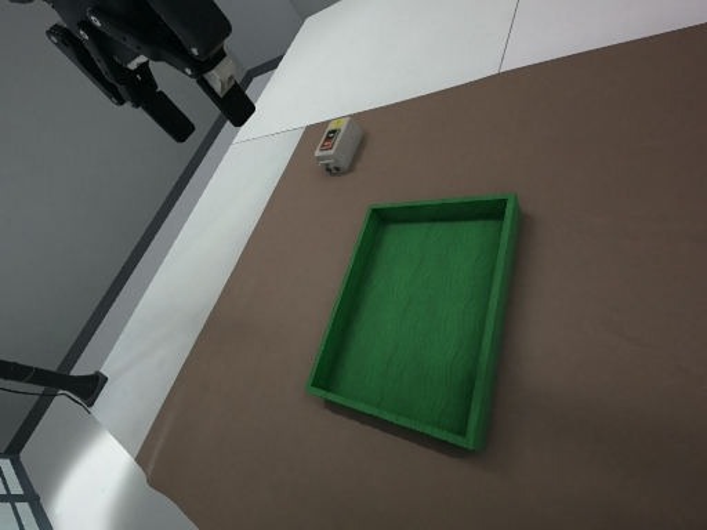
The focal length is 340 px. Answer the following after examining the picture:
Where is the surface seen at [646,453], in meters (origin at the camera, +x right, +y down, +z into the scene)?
(0.243, 0.156, 0.285)

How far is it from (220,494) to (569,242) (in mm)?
565

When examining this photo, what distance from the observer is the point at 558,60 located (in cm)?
52.7

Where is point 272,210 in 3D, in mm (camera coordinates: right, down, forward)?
(-180, -122, 768)

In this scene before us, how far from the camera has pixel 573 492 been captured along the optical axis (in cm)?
29.7

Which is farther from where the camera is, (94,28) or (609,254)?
(609,254)

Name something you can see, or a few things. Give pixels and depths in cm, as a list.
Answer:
- grey switch box (339, 155): 67.0 cm

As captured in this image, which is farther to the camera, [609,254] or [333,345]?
[333,345]

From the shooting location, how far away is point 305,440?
45.3 centimetres

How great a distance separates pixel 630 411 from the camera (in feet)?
0.992

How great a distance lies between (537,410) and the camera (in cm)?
33.8

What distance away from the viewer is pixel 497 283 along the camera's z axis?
1.242 ft

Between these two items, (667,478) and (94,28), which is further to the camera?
(667,478)

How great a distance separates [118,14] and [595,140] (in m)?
0.510

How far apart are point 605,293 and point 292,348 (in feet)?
1.364

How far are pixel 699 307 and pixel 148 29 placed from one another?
0.485 metres

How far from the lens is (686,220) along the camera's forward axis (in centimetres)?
34.9

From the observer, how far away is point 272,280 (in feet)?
2.123
